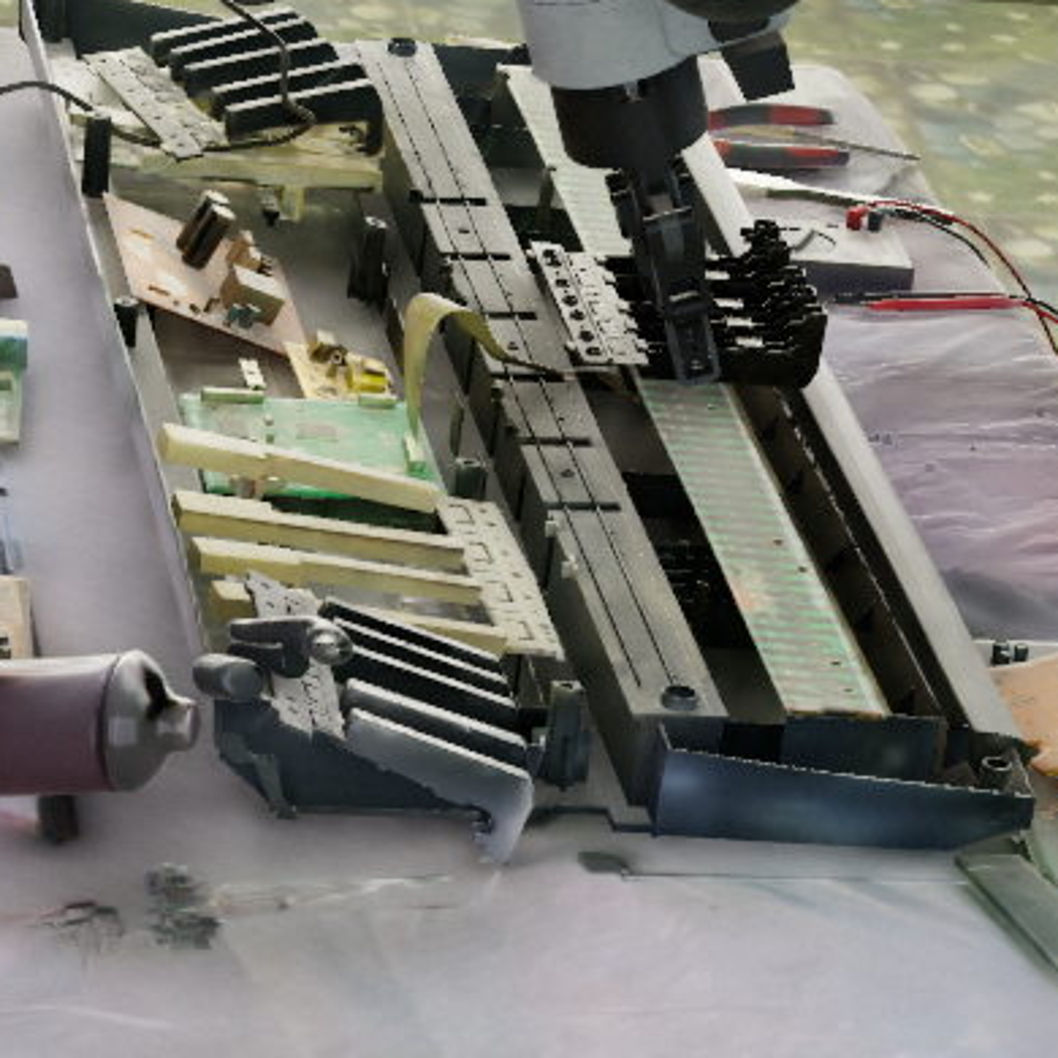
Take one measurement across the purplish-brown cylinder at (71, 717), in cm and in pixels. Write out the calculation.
Physical size ≈ 6.0 cm
Opposite edges: (68, 656), (76, 794)
Size in the image = √((76 - 68)² + (794 - 656)²) = 138 px
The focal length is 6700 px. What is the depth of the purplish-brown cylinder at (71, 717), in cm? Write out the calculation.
Distance from the camera = focal length × physical size / size in the image = 6700 × 6.0 / 138 = 291.3 cm
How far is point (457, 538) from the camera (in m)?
3.19
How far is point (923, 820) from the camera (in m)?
3.01
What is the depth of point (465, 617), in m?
3.19
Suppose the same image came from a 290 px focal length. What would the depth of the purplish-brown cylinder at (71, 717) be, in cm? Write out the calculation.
Distance from the camera = focal length × physical size / size in the image = 290 × 6.0 / 138 = 12.6 cm
